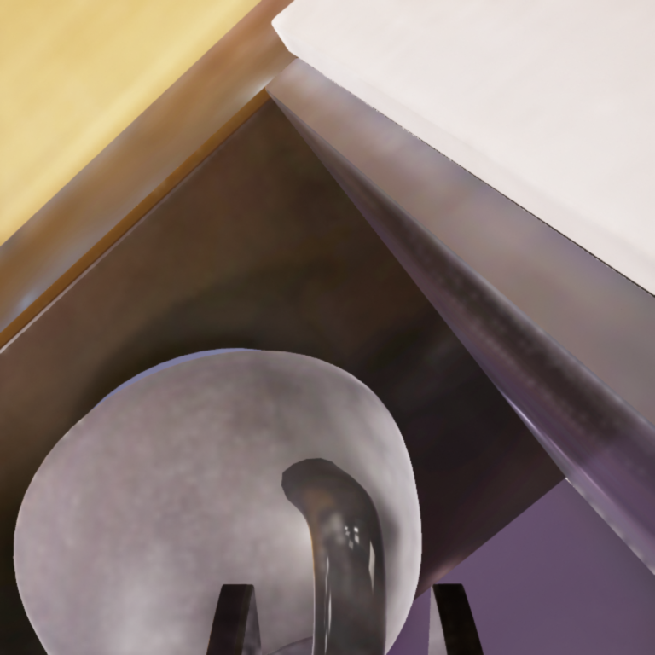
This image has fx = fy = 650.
<question>Measure pixel x=275, y=585 to pixel x=48, y=606, straight line.
Options: 1.2 inches | 0.8 inches | 2.4 inches | 1.7 inches</question>
<answer>2.4 inches</answer>
<question>Compare the depth of pixel x=447, y=37 and pixel x=147, y=510. Which is farther?
Options: pixel x=447, y=37 | pixel x=147, y=510</question>
<answer>pixel x=147, y=510</answer>
<question>Give me the depth of pixel x=382, y=590.
Options: 9.9 inches | 5.8 inches</question>
<answer>5.8 inches</answer>
